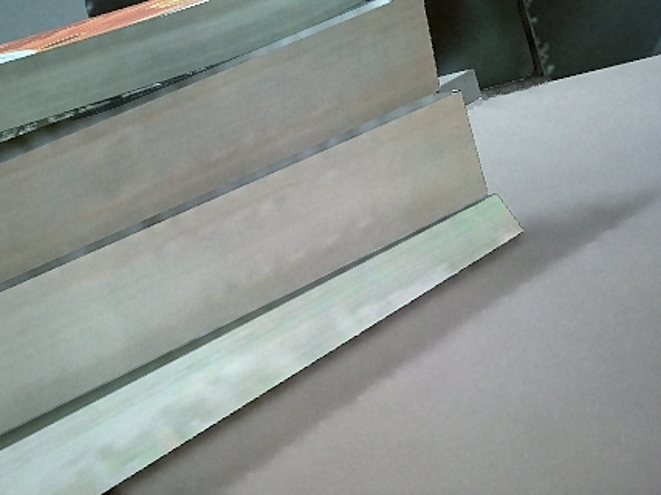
- Next, the distance between the spot at pixel (319,443) and the book at (237,375).
(A) 8.3cm (B) 4.5cm
- (B)
- Say the depth of the spot at pixel (180,472).
(A) 41.0cm (B) 24.0cm
- (A)
- Is the spot at pixel (319,443) nearer to the camera than the spot at pixel (581,249), or the other way round?
(A) the spot at pixel (319,443) (B) the spot at pixel (581,249)
- (A)
- what is distance of the book at (237,375) to the camera
(A) 433.4cm (B) 44.5cm (C) 202.9cm (D) 95.0cm
- (B)
- Quick check: how far is the spot at pixel (581,249) from the spot at pixel (180,472)?
(A) 11.3cm (B) 22.7cm (C) 45.5cm (D) 5.6cm
- (A)
- What's the distance to the spot at pixel (548,282) from the camera position?
(A) 11.0cm (B) 17.9cm (C) 29.2cm (D) 47.7cm
- (D)
